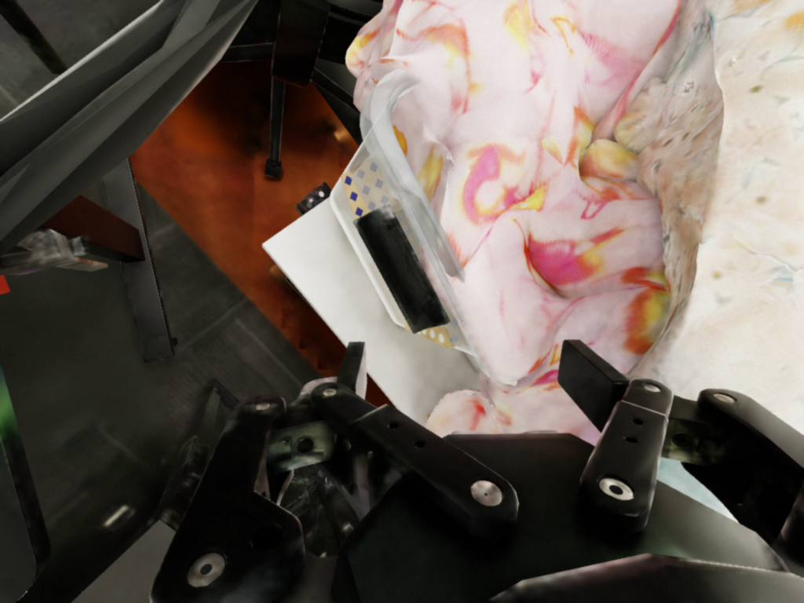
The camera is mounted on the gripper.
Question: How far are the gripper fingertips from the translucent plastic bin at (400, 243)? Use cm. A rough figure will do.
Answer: 16 cm.

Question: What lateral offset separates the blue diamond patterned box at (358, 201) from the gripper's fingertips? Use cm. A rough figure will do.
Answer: 7 cm to the left.

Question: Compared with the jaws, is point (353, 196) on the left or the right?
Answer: Left.

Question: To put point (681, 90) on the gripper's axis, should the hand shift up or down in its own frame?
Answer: Up.

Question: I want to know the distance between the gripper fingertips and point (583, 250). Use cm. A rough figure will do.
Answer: 17 cm.

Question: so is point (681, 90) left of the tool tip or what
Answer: No.

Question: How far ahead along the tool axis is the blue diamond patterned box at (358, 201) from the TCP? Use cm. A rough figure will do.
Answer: 25 cm.

